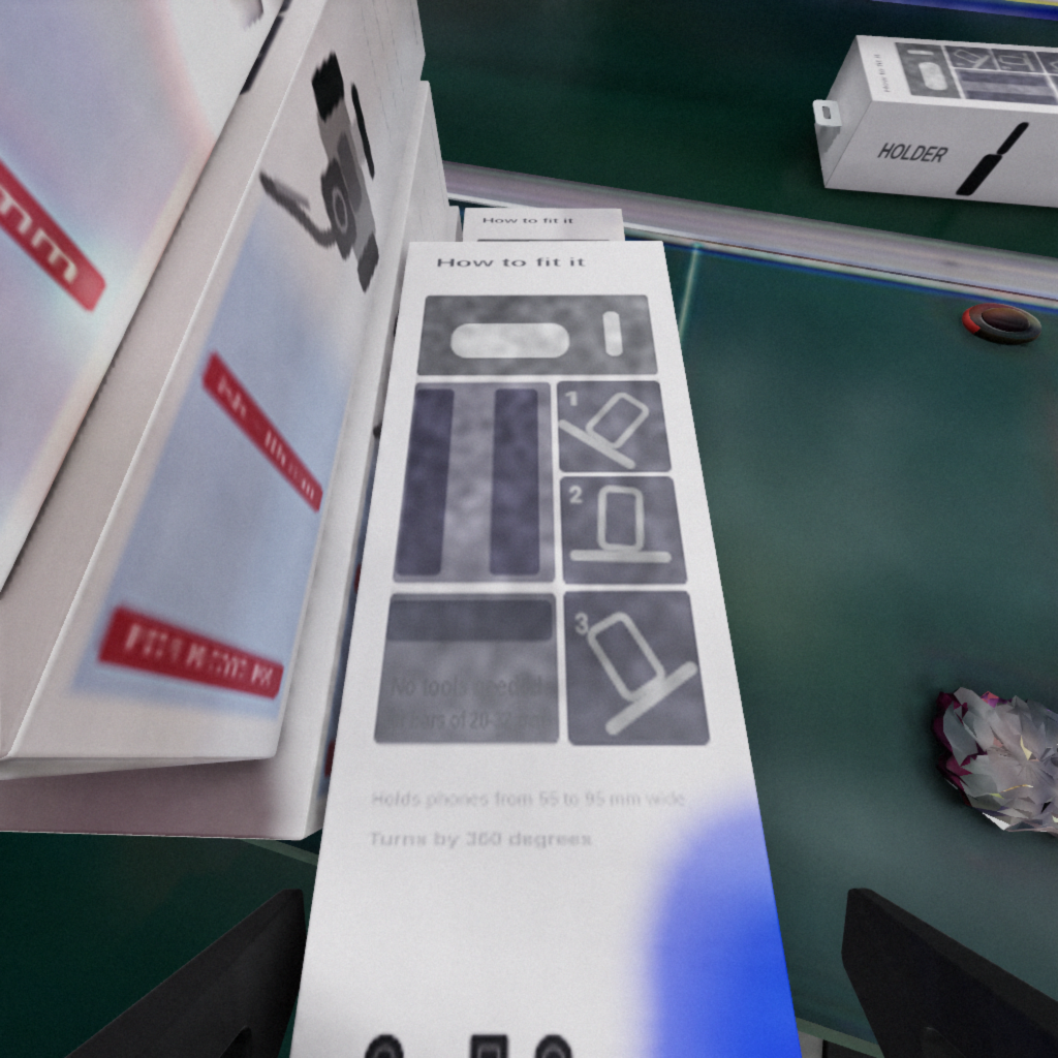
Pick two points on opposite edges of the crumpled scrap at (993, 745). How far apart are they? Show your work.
Actual size ≈ 3.7 cm
Edges: (993, 695), (993, 824)
Size in pixels = 824 − 695 = 129 px
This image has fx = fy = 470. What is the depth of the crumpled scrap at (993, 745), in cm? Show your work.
Depth = focal length × actual size / size in pixels = 470 × 3.7 / 129 = 13.5 cm
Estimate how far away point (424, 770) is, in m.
0.07
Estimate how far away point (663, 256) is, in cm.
11.6
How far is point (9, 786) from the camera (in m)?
0.07
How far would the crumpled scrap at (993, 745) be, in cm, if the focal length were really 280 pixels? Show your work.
Depth = focal length × actual size / size in pixels = 280 × 3.7 / 129 = 8.0 cm
